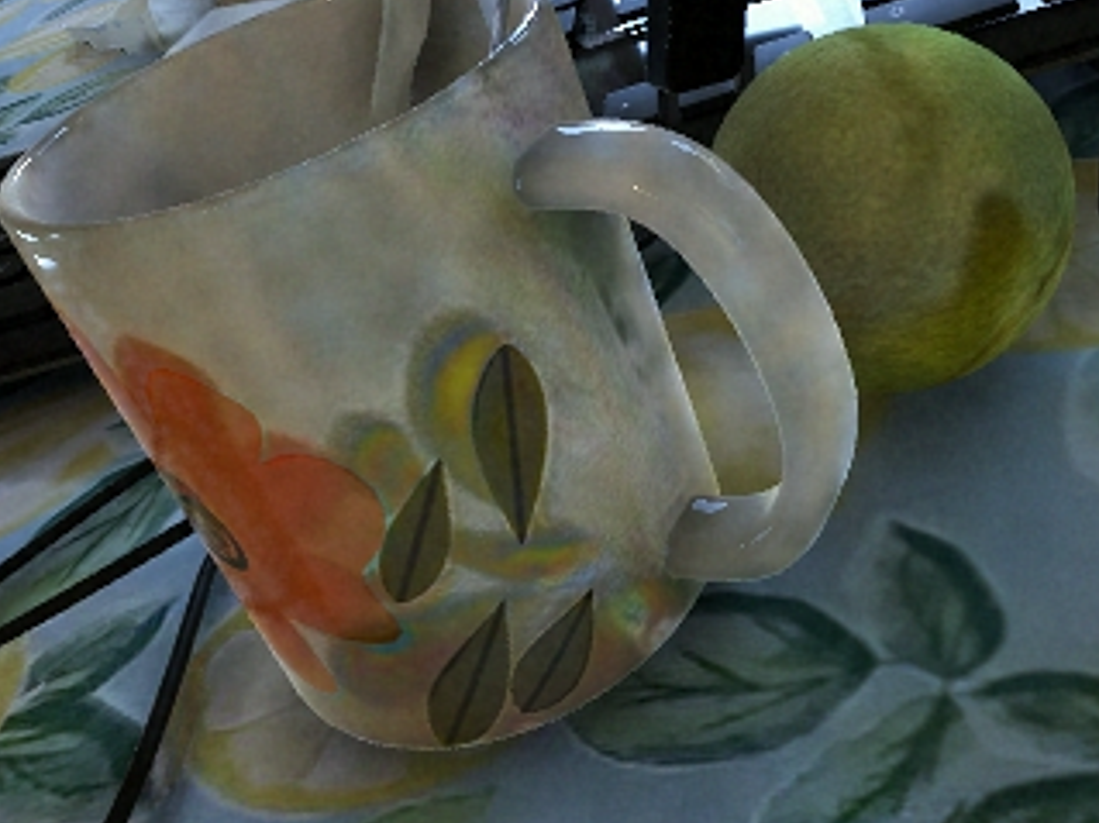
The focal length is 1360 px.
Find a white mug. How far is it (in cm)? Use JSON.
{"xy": [480, 559], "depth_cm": 19.0}
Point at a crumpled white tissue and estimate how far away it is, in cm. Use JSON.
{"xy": [122, 29], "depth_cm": 65.6}
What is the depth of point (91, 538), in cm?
29.7
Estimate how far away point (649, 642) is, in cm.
21.1
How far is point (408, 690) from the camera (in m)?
0.201
